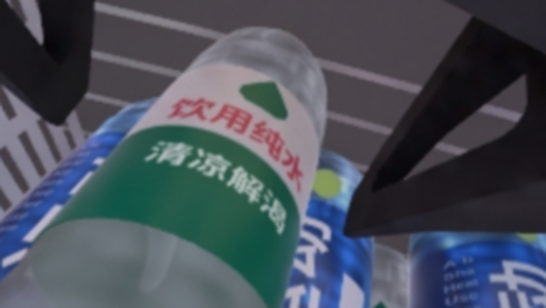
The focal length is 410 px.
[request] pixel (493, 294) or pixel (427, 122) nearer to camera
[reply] pixel (427, 122)
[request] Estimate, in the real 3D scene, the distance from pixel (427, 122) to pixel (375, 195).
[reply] 0.8 in
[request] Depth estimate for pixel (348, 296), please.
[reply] 5.6 in
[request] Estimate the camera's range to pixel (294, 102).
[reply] 5.6 in
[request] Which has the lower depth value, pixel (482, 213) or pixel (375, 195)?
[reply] pixel (482, 213)
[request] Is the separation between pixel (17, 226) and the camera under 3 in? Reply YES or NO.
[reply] NO
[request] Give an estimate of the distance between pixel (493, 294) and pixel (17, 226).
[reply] 6.6 in
